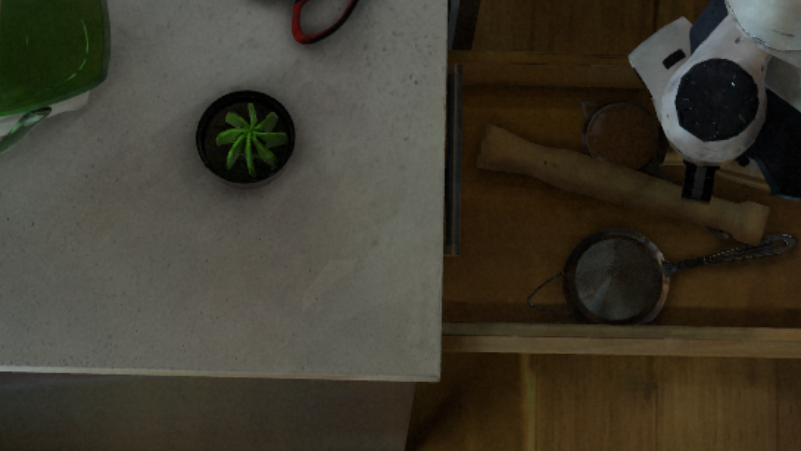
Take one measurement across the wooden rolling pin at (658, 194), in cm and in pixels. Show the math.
Physical size ≈ 27.6 cm
Edges: (481, 144), (766, 225)
Apparent size = √((766 − 481)² + (225 − 144)²) = 296 px
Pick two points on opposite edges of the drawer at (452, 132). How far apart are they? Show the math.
Physical size ≈ 17.1 cm
Edges: (451, 256), (454, 63)
Apparent size = √((454 − 451)² + (256 − 63)²) = 193 px
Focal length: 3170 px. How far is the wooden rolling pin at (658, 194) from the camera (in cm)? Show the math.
Distance = focal length × physical size / apparent size = 3170 × 27.6 / 296 = 295.6 cm
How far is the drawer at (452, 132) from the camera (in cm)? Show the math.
Distance = focal length × physical size / apparent size = 3170 × 17.1 / 193 = 280.9 cm
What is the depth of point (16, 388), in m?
2.96
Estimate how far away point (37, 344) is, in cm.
266.4
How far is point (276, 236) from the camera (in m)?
2.68
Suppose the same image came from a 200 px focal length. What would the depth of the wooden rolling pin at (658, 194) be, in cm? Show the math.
Distance = focal length × physical size / apparent size = 200 × 27.6 / 296 = 18.6 cm
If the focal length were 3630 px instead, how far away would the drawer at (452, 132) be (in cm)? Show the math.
Distance = focal length × physical size / apparent size = 3630 × 17.1 / 193 = 321.6 cm
